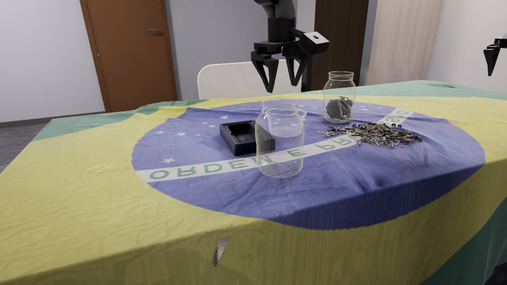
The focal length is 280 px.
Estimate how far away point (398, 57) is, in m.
2.131
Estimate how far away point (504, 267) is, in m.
1.283
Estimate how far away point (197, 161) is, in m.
0.697
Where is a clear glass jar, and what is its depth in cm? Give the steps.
Location: (272, 121)
Edges: (279, 97), (279, 178)
Apparent size = 178 - 97 = 81 px
Actual size ~ 17.5 cm
Distance from the camera = focal length * actual size / apparent size = 280 * 17.5 / 81 = 60.5 cm
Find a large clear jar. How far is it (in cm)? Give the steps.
Location: (339, 103)
Edges: (339, 122), (340, 71)
Apparent size = sqrt((340 - 339)**2 + (122 - 71)**2) = 51 px
Actual size ~ 17.6 cm
Distance from the camera = focal length * actual size / apparent size = 280 * 17.6 / 51 = 96.6 cm
